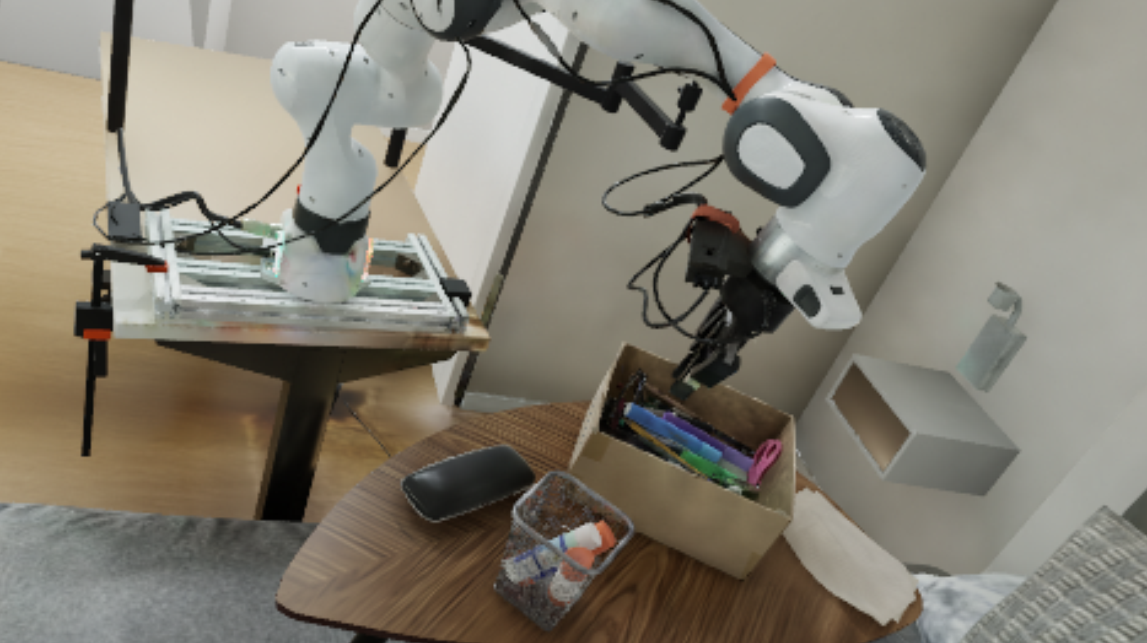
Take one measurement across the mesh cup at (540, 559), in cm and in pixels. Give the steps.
Physical size ≈ 13.6 cm
Edge pixels: (507, 600), (596, 493)
Size in the image = √((596 − 507)² + (600 − 493)²) = 139 px
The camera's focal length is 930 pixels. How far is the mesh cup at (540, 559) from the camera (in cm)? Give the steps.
Distance = focal length × physical size ÷ size in the image = 930 × 13.6 ÷ 139 = 91.0 cm
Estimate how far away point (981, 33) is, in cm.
227.6
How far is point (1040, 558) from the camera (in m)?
1.959
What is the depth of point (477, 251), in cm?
256.0
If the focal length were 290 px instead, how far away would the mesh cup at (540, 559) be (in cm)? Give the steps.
Distance = focal length × physical size ÷ size in the image = 290 × 13.6 ÷ 139 = 28.4 cm
